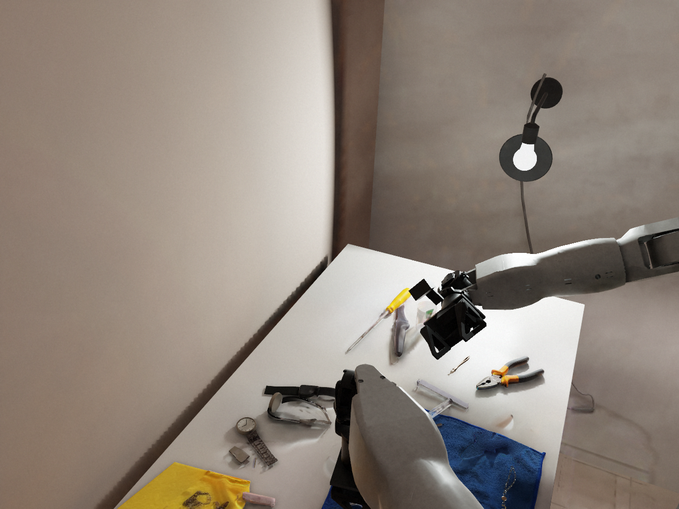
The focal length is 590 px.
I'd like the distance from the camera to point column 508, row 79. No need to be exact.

Approximately 1.6 metres.

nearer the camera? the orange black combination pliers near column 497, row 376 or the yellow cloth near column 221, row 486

The yellow cloth.

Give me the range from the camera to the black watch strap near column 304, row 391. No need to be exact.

Approximately 1.2 metres.

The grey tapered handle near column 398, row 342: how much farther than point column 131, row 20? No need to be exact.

Approximately 0.5 metres.

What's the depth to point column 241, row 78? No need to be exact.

Approximately 1.1 metres.

